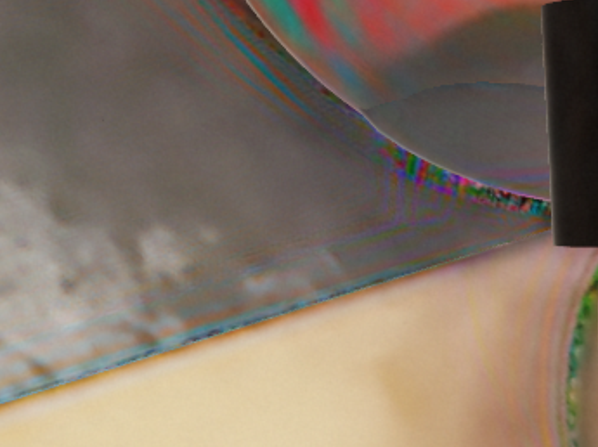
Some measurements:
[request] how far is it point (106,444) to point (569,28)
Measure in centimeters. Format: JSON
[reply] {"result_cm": 20.1}
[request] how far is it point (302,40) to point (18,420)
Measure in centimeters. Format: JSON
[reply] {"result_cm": 12.7}
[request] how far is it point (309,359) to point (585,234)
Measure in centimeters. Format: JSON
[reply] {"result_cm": 20.3}
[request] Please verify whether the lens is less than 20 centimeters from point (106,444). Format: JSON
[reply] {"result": false}
